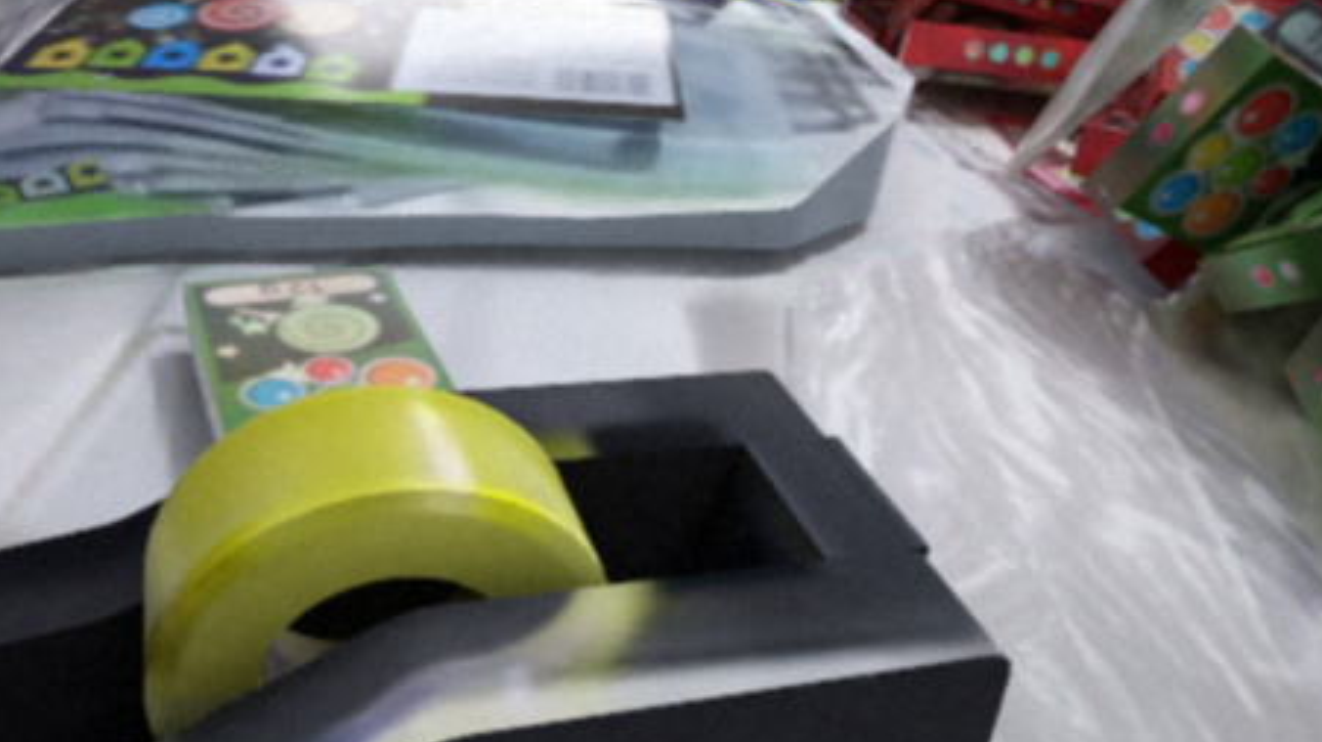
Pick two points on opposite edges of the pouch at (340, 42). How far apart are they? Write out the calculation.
Physical size ≈ 19.0 cm
Edge pixels: (41, 28), (674, 58)
Size in pixels = √((674 − 41)² + (58 − 28)²) = 634 px
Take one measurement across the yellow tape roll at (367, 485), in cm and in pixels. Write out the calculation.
Physical size ≈ 4.1 cm
Edge pixels: (144, 599), (547, 459)
Size in pixels = √((547 − 144)² + (599 − 459)²) = 427 px
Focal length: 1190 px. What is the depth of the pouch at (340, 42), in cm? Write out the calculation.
Distance = focal length × physical size ÷ size in pixels = 1190 × 19.0 ÷ 634 = 35.7 cm
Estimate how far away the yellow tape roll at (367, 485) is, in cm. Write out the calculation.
Distance = focal length × physical size ÷ size in pixels = 1190 × 4.1 ÷ 427 = 11.4 cm
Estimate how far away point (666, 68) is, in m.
0.35
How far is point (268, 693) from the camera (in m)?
0.11
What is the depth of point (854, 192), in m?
0.34
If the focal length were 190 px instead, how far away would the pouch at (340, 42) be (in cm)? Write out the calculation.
Distance = focal length × physical size ÷ size in pixels = 190 × 19.0 ÷ 634 = 5.7 cm
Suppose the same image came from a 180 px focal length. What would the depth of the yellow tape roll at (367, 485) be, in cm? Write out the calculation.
Distance = focal length × physical size ÷ size in pixels = 180 × 4.1 ÷ 427 = 1.7 cm
